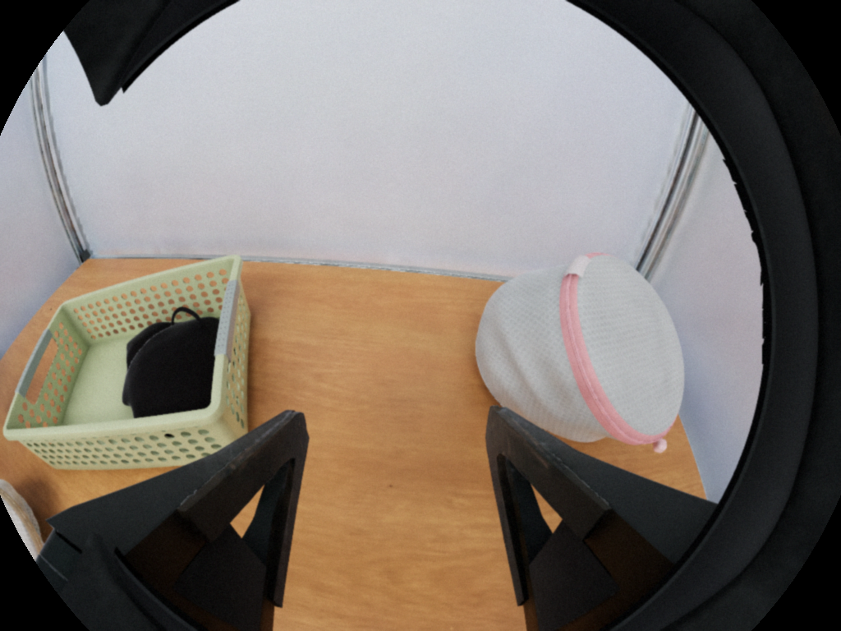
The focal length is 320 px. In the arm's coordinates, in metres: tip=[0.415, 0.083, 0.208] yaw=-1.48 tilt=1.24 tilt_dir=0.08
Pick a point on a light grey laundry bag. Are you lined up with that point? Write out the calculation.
Light grey laundry bag: at (536, 342)
Where the gripper would land if it went straight down: (394, 520)
Offset right in the image ~ 0.099 m
Offset up in the image ~ 0.098 m
Image right, in the arm's axes = (cos(yaw), sin(yaw)) = (cos(-1.48), sin(-1.48)) = (0.091, -0.996)
Image up, in the arm's axes = (-sin(yaw), cos(yaw)) = (0.996, 0.091)
Move = offset right * image right + offset up * image up = 0.099 * (0.091, -0.996) + 0.098 * (0.996, 0.091) = (0.107, -0.090) m
New position = tip + move = (0.415, 0.083) + (0.107, -0.090) = (0.522, -0.007) m
Distance to move = sqrt(0.107**2 + (-0.090)**2) = 0.140 m
Lined up (within 0.02 m)? 0.140 >= 0.02, so no
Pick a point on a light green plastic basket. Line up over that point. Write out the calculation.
Light green plastic basket: at (99, 412)
Where the gripper would land if it went straight down: (394, 520)
Offset right in the image ~ -0.339 m
Offset up in the image ~ 0.045 m
Image right, in the arm's axes = (cos(yaw), sin(yaw)) = (cos(-1.48), sin(-1.48)) = (0.091, -0.996)
Image up, in the arm's axes = (-sin(yaw), cos(yaw)) = (0.996, 0.091)
Move = offset right * image right + offset up * image up = -0.339 * (0.091, -0.996) + 0.045 * (0.996, 0.091) = (0.014, 0.342) m
New position = tip + move = (0.415, 0.083) + (0.014, 0.342) = (0.429, 0.425) m
Distance to move = sqrt(0.014**2 + 0.342**2) = 0.342 m
Already lined up (within 0.02 m)? 0.342 >= 0.02, so no
